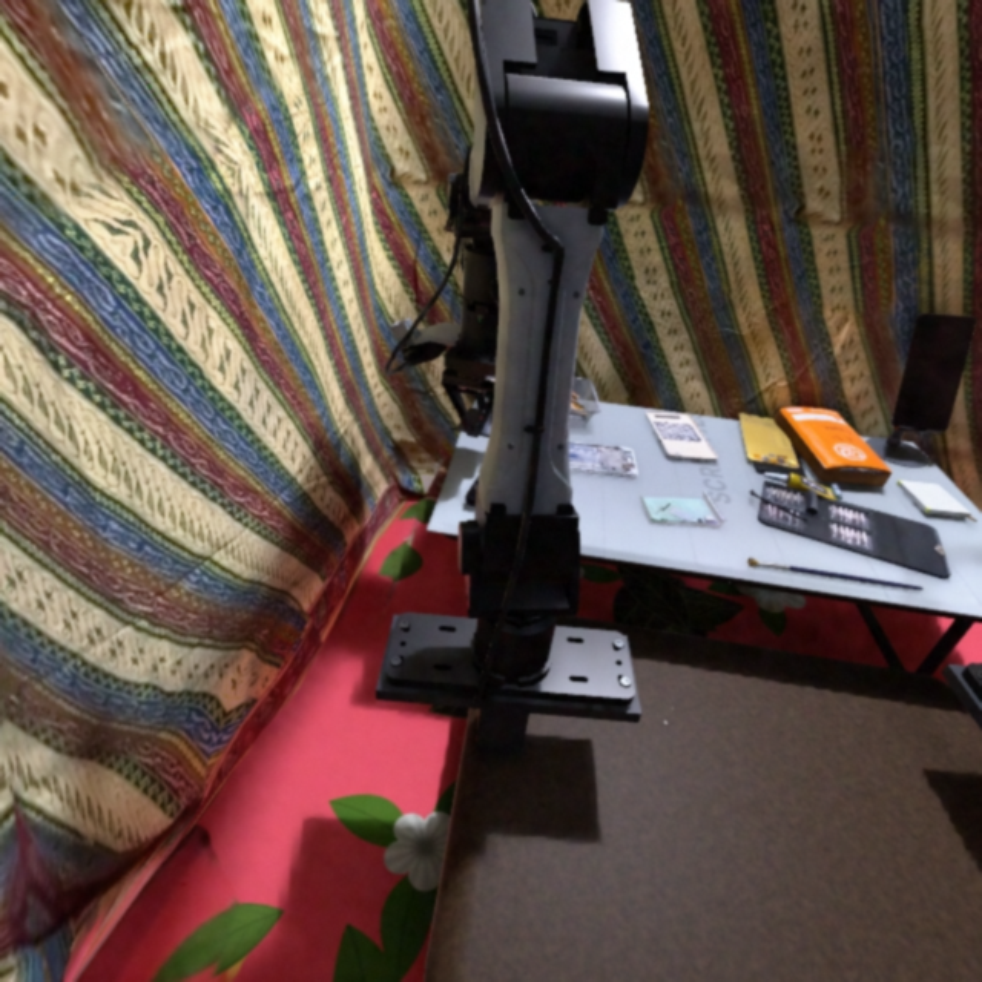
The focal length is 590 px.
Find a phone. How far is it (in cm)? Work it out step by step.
Pixel: (936, 341)
Opposite edges: (919, 429), (948, 314)
Size in the image = √((948 − 919)² + (429 − 314)²) = 119 px
Real size ≈ 15.3 cm
Depth = focal length × real size / size in the image = 590 × 15.3 / 119 = 75.9 cm
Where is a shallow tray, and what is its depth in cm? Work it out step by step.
Pixel: (649, 507)
Opposite edges: (644, 509), (719, 509)
Size in the image = 719 − 644 = 75 px
Real size ≈ 9.0 cm
Depth = focal length × real size / size in the image = 590 × 9.0 / 75 = 70.8 cm
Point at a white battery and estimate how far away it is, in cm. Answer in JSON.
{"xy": [944, 505], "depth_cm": 73.4}
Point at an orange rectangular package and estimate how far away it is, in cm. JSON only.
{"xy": [840, 447], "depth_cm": 78.3}
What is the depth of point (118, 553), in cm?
39.7
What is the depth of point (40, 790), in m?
0.326
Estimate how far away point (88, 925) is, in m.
0.368
